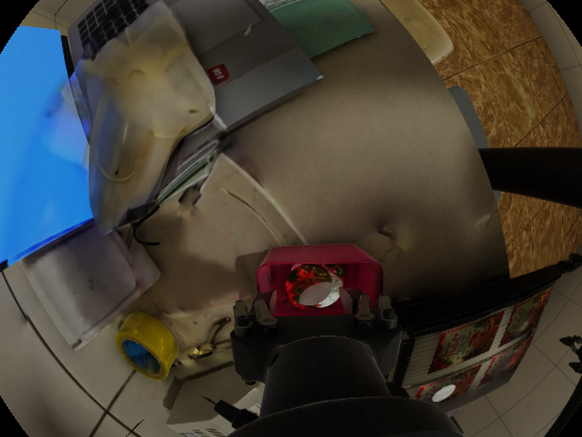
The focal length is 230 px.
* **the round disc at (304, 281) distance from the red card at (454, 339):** 26.1 centimetres.
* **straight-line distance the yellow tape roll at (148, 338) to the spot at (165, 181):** 23.3 centimetres.
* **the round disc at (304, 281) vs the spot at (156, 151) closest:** The spot at (156, 151).
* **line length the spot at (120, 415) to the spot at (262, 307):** 35.3 centimetres.
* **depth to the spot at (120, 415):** 19.6 centimetres.
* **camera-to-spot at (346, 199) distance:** 26.5 centimetres.
